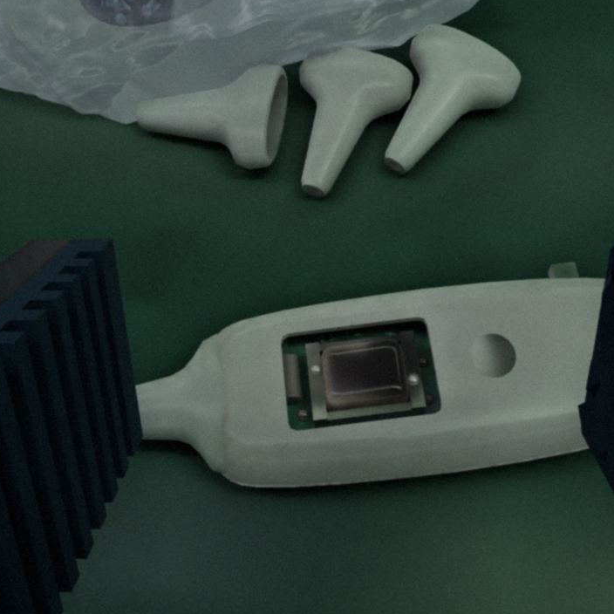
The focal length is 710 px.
Q1. What distance separates the spot at pixel column 285, row 304 from the camera?
A1. ~6.0 inches.

Q2. What is the distance between the camera and the spot at pixel column 430, row 497?
A2. ~5.2 inches.

Q3. Depth reading at the spot at pixel column 332, row 382?
A3. ~4.9 inches.

Q4. Tell me the distance from the camera to the spot at pixel column 545, row 219.
A4. ~6.1 inches.

Q5. The spot at pixel column 380, row 381 is how far from the camera?
A5. ~4.9 inches.

